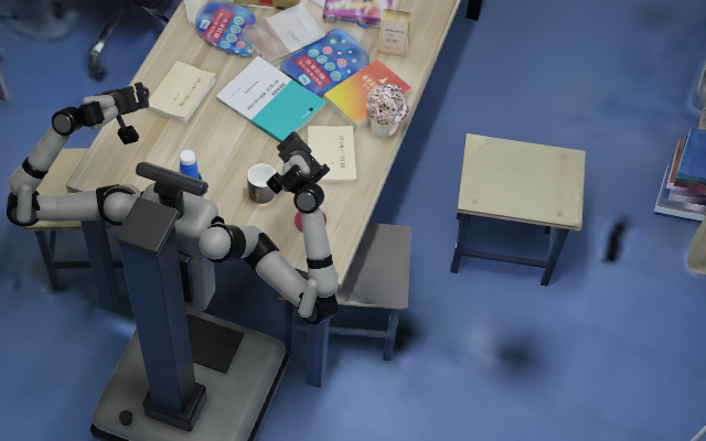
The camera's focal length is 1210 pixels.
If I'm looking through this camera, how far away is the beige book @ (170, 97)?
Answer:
12.0 feet.
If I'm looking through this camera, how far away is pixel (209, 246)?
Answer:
9.7 feet.
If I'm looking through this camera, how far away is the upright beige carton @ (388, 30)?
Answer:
12.2 feet.
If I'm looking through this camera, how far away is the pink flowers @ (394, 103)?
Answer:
11.5 feet.
